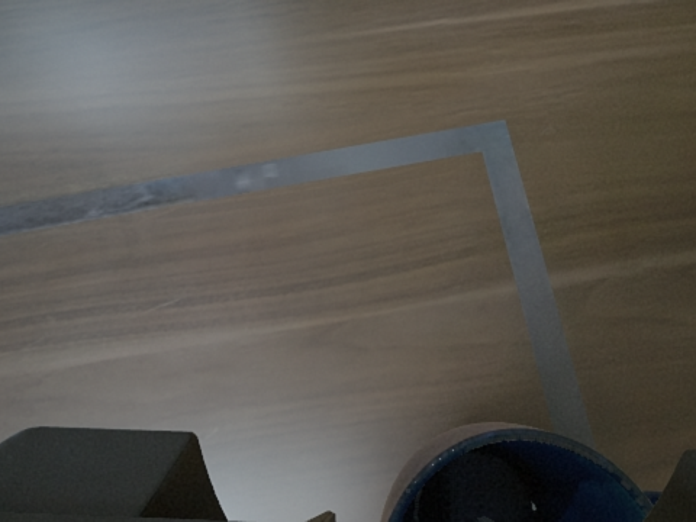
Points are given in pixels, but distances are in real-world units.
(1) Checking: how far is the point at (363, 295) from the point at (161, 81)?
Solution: Approximately 0.182 m.
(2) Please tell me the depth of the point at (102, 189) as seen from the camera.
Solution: Approximately 0.294 m.
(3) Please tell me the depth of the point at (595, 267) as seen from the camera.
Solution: Approximately 0.256 m.
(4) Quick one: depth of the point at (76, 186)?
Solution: Approximately 0.296 m.
